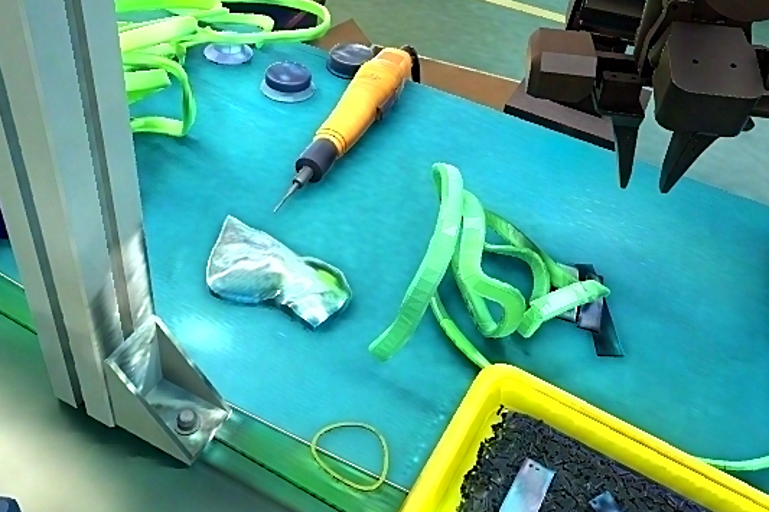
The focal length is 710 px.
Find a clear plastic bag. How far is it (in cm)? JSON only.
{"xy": [233, 267], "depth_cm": 51.1}
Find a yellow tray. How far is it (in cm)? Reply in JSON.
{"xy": [716, 486], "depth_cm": 41.4}
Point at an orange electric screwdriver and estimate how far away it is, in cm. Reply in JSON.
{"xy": [384, 71], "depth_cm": 71.8}
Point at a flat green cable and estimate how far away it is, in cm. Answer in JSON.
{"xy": [452, 191], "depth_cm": 43.2}
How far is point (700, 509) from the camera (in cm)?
41.3
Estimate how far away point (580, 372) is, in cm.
49.5
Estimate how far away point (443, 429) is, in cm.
44.6
